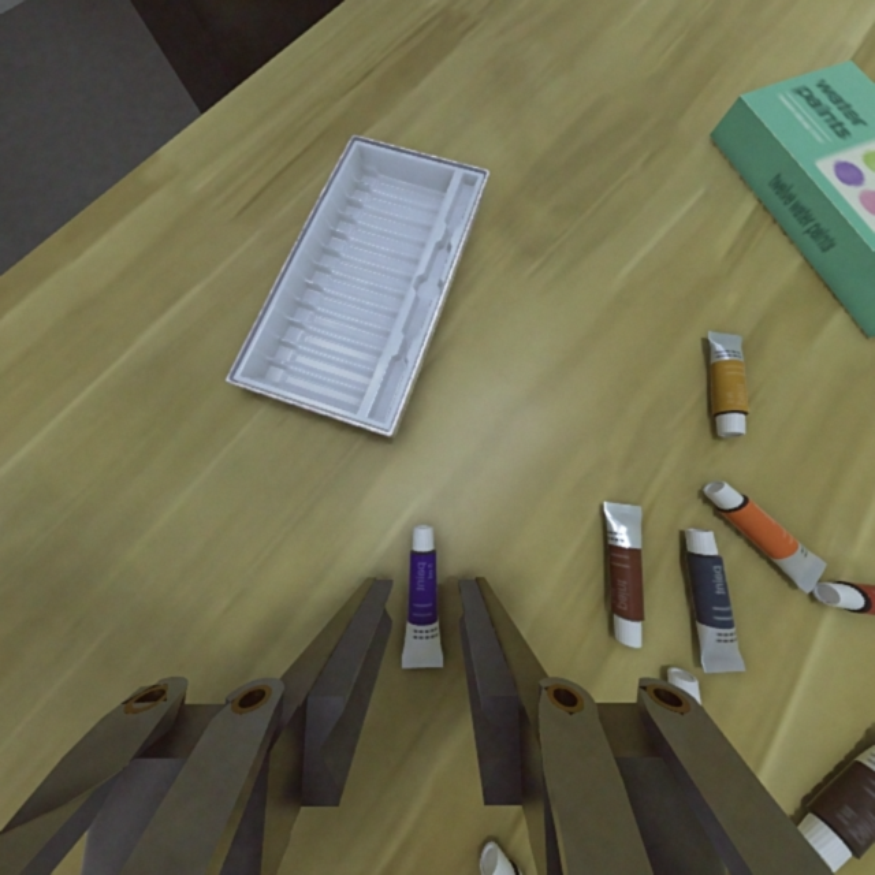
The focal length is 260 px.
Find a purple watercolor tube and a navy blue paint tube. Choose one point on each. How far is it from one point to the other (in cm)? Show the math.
Purple watercolor tube: pixel (420, 655), depth: about 12.3 cm
Navy blue paint tube: pixel (723, 659), depth: about 12.4 cm
Offset in the image plane: about 14.4 cm
Depth offset = 12.4 - 12.3 = 0.1 cm
Distance = sqrt(offset in the image plane^2 + depth offset^2) = sqrt(14.4^2 + 0.1^2) = 14.4 cm
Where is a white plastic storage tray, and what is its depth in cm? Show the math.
Pixel: (365, 302)
Opposite edges: (291, 252), (442, 307)
Size in pixels = sqrt((442 - 291)^2 + (307 - 252)^2) = 161 px
Physical size: about 9.6 cm
Depth = focal length * physical size / size in pixels = 260 * 9.6 / 161 = 15.5 cm
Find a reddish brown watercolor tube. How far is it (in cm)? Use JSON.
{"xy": [630, 547], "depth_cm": 12.8}
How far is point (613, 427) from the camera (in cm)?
15.1
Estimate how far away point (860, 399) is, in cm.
15.5
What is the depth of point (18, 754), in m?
0.120
